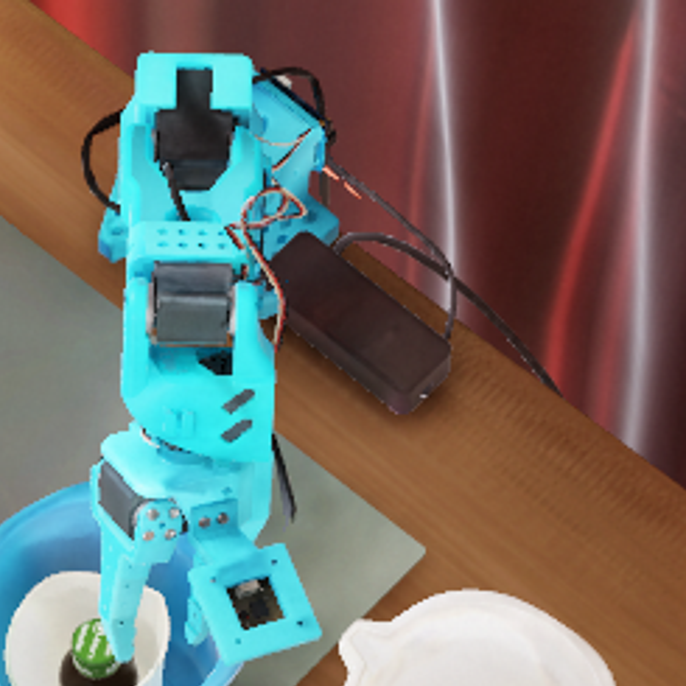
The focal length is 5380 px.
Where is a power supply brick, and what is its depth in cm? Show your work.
Pixel: (401, 343)
Edges: (327, 357), (382, 288)
Span in pixels = √((382 - 327)² + (357 - 288)²) = 88 px
Real span ≈ 4.2 cm
Distance from the camera = focal length × real span / span in pixels = 5380 × 4.2 / 88 = 256.8 cm
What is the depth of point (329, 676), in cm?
246.6
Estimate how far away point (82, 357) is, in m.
2.54
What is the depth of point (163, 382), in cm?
220.8
